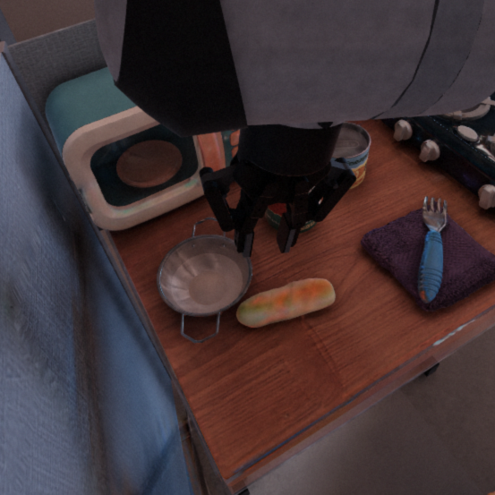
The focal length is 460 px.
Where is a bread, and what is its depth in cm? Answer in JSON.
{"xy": [318, 292], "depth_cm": 45.0}
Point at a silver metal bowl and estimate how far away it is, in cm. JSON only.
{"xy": [191, 285], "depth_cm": 49.5}
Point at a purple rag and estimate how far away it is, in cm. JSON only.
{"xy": [391, 251], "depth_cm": 48.5}
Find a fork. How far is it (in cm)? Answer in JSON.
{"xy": [434, 248], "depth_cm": 46.5}
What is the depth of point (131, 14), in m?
0.145
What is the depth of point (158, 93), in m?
0.159
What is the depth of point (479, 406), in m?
1.058
